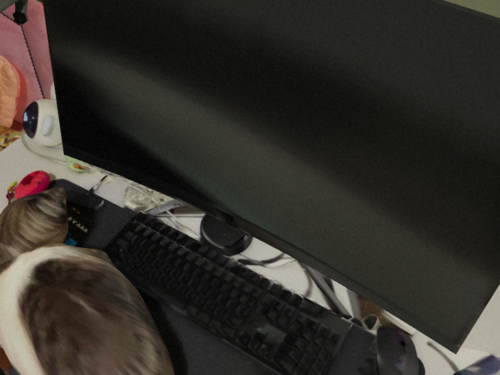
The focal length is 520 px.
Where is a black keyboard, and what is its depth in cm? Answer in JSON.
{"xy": [303, 334], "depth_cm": 82.4}
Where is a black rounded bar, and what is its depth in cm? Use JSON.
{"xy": [71, 196], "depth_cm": 103.3}
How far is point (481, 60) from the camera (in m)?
0.522
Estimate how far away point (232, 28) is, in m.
0.668
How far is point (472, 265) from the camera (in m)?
0.637
